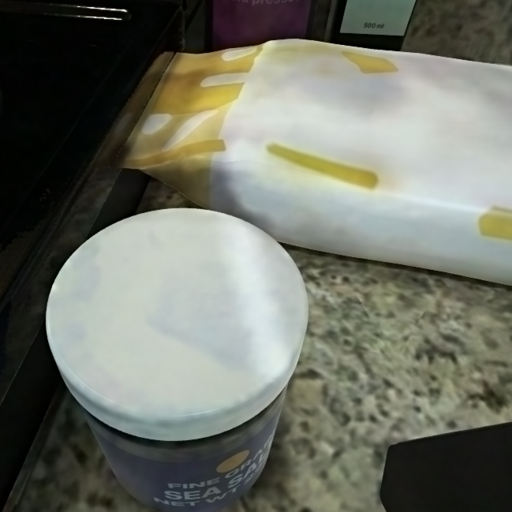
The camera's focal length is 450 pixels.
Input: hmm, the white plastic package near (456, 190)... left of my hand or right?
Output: It's right for the white plastic package.
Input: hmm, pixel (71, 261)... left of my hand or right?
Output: It's left for pixel (71, 261).
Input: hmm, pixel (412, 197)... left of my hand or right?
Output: It's right for pixel (412, 197).
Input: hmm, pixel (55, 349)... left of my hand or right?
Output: It's left for pixel (55, 349).
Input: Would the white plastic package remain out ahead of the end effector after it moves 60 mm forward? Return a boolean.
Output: True
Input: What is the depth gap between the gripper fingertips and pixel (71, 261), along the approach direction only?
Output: Roughly 51 mm ahead of the tips.
